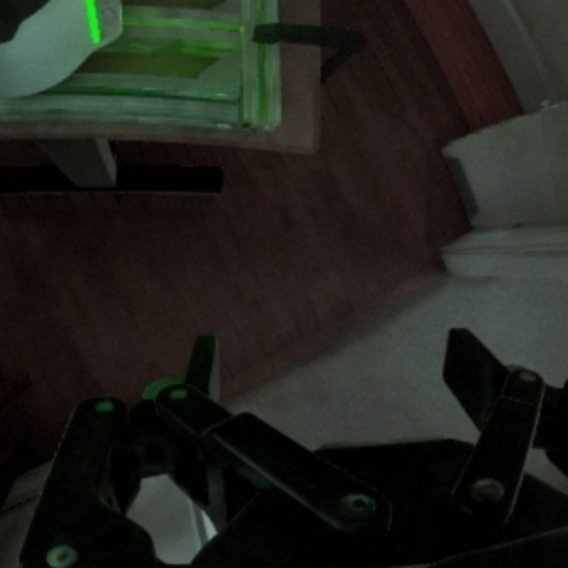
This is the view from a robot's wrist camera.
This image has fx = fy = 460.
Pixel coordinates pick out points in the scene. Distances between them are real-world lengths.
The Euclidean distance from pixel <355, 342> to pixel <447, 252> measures 41.5 centimetres.
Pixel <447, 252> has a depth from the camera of 139.7 centimetres.
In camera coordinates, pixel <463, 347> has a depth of 14.7 centimetres.
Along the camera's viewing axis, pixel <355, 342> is 133.7 centimetres out.
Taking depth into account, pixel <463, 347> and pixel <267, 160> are 117.0 centimetres apart.
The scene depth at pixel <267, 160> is 125.4 centimetres.
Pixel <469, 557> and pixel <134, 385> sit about 122.8 centimetres from each other.
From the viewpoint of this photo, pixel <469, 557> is 3.8 centimetres away.
